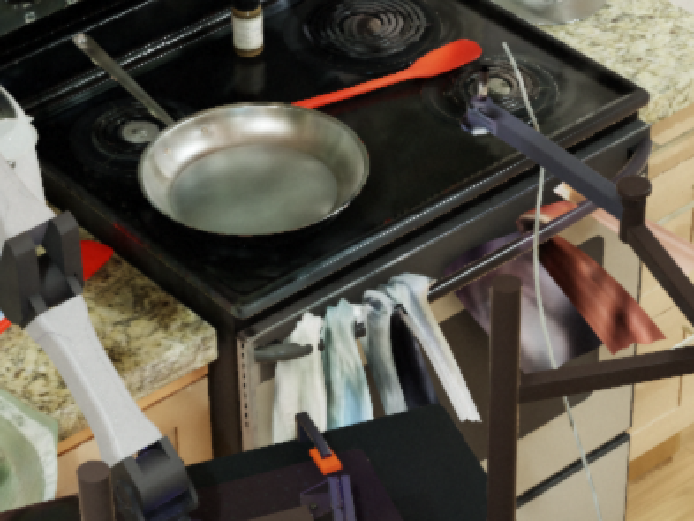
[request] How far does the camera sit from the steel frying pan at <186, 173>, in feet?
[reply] 12
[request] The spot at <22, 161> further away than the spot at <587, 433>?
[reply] no
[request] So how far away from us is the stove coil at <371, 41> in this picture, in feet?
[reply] 13
